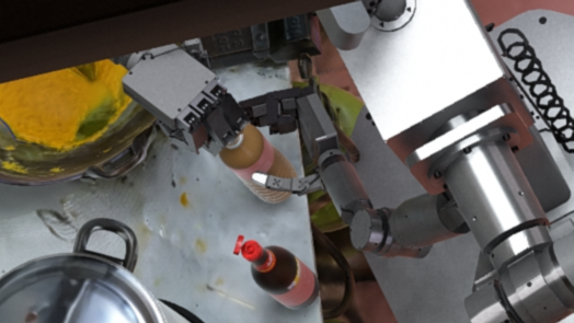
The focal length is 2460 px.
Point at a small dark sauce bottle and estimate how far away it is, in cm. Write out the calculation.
Pixel: (275, 268)
Edge pixels: (261, 287), (289, 251)
Size in the image = √((289 - 261)² + (287 - 251)²) = 46 px
Real size ≈ 7.0 cm
Distance from the camera = focal length × real size / size in the image = 2460 × 7.0 / 46 = 374.3 cm
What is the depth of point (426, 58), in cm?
311.9
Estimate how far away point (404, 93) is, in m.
3.12
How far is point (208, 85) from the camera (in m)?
3.51
